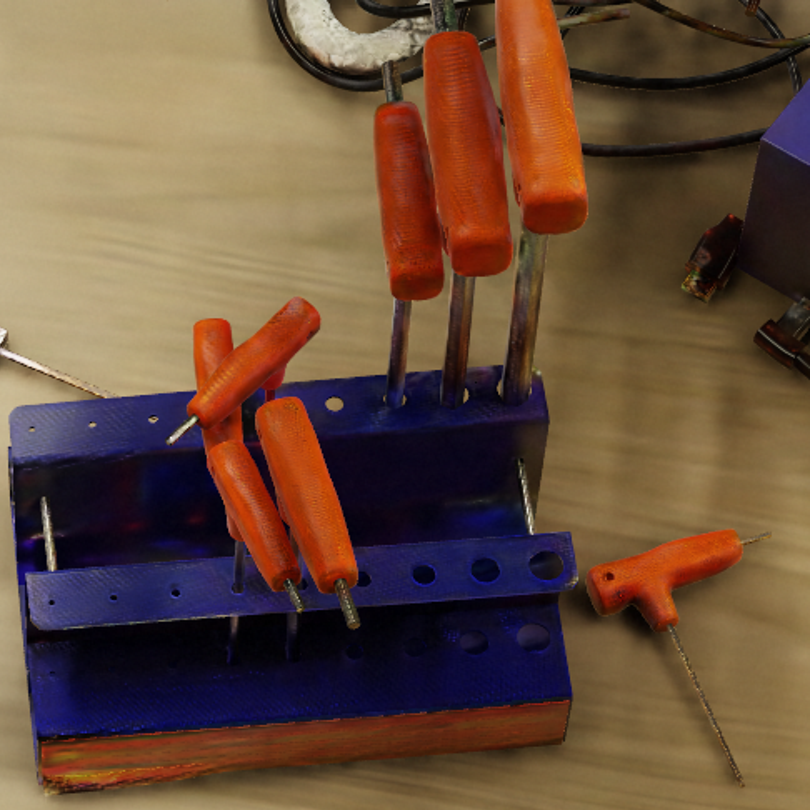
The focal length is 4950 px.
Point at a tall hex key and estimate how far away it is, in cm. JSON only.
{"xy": [465, 97], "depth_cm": 164.4}
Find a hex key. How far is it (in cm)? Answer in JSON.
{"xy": [254, 504], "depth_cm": 166.0}
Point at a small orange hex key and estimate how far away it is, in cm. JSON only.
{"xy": [610, 589], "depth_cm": 179.0}
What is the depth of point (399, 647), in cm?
175.6
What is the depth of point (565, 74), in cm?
162.1
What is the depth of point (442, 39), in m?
1.661
